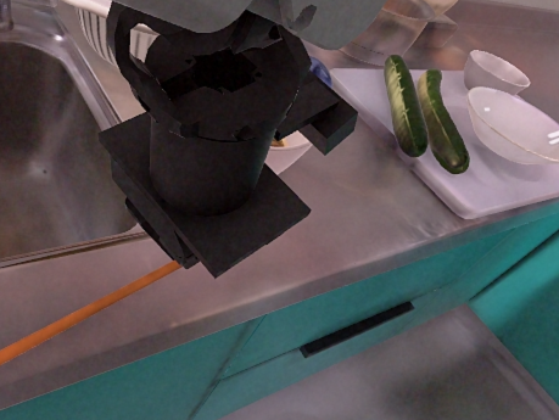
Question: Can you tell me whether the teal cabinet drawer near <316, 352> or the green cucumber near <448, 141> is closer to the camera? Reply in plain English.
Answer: That would be the green cucumber.

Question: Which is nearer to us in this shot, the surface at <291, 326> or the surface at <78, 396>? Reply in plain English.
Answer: Should be the surface at <78, 396>.

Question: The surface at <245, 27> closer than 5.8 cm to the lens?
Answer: No

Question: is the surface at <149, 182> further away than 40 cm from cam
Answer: No

